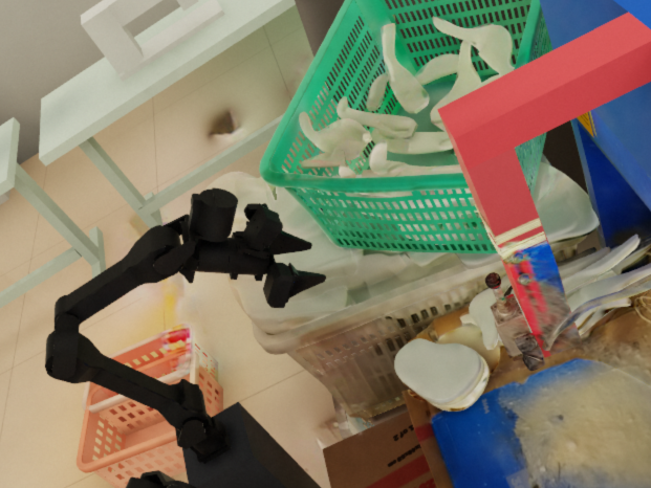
[request] I'd like to know which is nearer the camera: the green plastic basket near x=412, y=174 or the long thin curved strip near x=588, y=304.
[reply] The long thin curved strip
[request] Estimate depth: pixel x=414, y=157.
[reply] 1.461 meters
[request] How far is the green plastic basket near x=412, y=174 to the long thin curved strip near x=588, y=304?
[reply] 0.381 meters
[request] Range to pixel x=594, y=385?
[reply] 1.109 meters
[request] need distance pixel x=197, y=42 to pixel x=90, y=113
[reply] 0.493 meters
[request] Where along the depth axis is pixel x=467, y=458, counting from the camera?
[reply] 1.116 meters
[request] Between pixel x=594, y=385 and pixel x=467, y=458, what's the distance?
[reply] 0.225 meters
